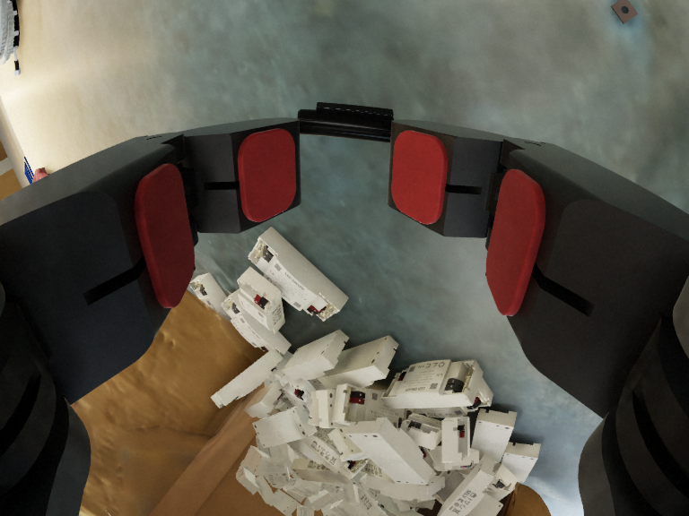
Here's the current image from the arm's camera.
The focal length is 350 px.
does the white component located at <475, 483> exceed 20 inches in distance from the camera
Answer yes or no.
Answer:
no
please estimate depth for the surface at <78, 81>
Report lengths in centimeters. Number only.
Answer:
32.0
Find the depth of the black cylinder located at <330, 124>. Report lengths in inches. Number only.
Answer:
5.7
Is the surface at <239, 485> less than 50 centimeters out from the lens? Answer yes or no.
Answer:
no
